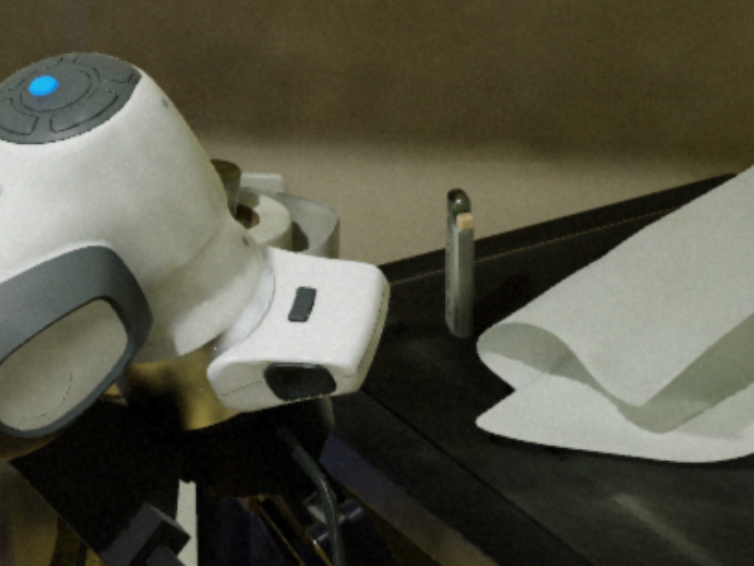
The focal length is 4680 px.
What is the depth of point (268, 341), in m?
2.096
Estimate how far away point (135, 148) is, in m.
2.027
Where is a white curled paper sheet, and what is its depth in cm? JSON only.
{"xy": [719, 280], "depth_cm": 252.2}
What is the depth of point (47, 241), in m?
2.026
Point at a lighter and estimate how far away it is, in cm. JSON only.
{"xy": [462, 243], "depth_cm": 254.0}
